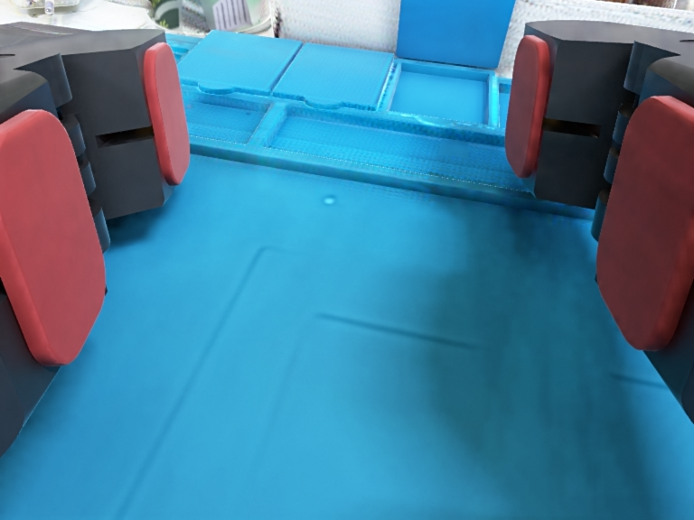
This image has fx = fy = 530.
(1) From where this photo was taken, how far away is point (545, 364)?
Solution: 12.5 centimetres
(2) How far is point (249, 403) from me, looking through this camera?
Solution: 11.4 centimetres
(3) Tell me how far into the scene point (590, 61) sits, measured from the camera.
Solution: 11.5 centimetres
